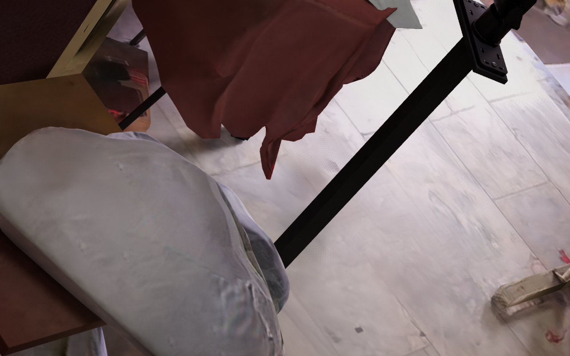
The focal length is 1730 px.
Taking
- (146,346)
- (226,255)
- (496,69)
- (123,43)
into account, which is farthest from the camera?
(123,43)

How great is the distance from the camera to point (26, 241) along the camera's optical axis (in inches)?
106.39

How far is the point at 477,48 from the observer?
340.2 cm

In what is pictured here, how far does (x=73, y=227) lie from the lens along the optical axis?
8.994 ft

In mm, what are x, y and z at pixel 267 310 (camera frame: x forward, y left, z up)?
(2883, 29, -221)

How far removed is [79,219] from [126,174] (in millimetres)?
142

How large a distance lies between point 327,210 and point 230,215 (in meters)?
0.78

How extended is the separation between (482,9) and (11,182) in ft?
3.95

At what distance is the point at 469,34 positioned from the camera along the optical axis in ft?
11.28

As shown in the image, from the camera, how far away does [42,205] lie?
2730 millimetres

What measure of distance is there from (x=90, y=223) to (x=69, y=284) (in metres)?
0.11

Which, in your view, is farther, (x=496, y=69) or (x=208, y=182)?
(x=496, y=69)

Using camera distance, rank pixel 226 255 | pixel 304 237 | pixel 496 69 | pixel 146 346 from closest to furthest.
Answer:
1. pixel 146 346
2. pixel 226 255
3. pixel 496 69
4. pixel 304 237

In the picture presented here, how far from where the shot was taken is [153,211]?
2849 millimetres

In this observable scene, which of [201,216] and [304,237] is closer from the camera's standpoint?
[201,216]

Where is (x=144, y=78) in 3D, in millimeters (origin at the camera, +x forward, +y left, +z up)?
(4074, 332, 235)

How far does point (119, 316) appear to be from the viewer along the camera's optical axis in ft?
8.87

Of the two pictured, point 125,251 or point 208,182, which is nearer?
point 125,251

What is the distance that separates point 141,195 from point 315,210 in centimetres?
97.3

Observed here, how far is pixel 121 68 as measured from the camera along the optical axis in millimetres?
4048

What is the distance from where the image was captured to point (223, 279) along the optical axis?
2.86 meters

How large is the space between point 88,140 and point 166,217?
18.3 centimetres

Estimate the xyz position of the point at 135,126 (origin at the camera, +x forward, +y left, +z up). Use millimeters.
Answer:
(3971, 345, 118)
